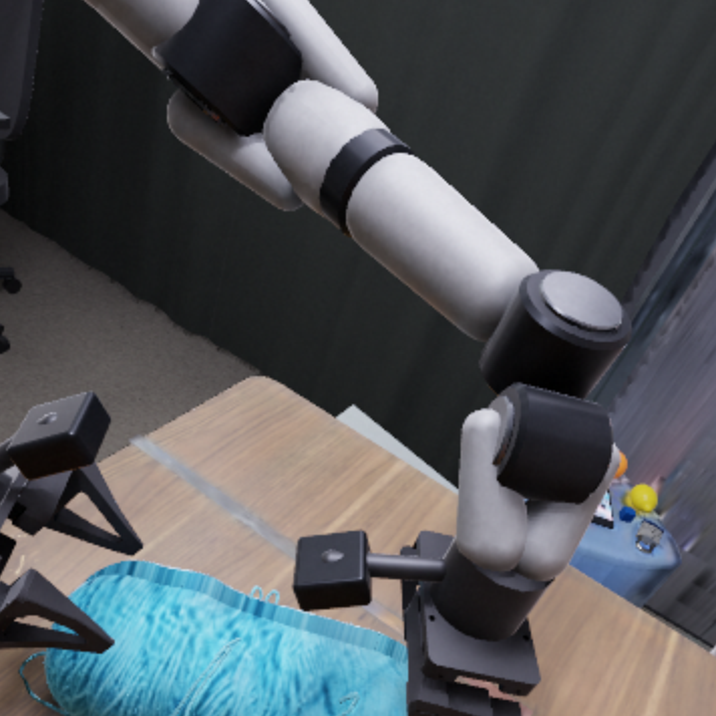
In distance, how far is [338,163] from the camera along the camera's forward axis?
45.2 centimetres

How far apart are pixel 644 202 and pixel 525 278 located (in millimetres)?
1452

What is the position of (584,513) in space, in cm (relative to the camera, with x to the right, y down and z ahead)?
(11.7, 8.5, 36.1)

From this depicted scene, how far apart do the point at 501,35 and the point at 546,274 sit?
153.0cm

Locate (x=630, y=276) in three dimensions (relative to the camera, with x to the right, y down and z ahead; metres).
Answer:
(0.638, -0.164, 1.765)

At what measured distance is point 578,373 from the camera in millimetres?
373

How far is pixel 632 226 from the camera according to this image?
1.734 metres

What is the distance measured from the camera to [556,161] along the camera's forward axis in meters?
1.779

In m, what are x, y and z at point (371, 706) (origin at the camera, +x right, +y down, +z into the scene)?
(0.008, 0.233, 0.427)

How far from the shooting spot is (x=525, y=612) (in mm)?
367

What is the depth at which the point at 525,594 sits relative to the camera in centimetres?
35.4

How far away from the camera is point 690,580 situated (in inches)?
76.95

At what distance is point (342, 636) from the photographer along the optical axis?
493 millimetres

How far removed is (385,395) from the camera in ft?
7.191
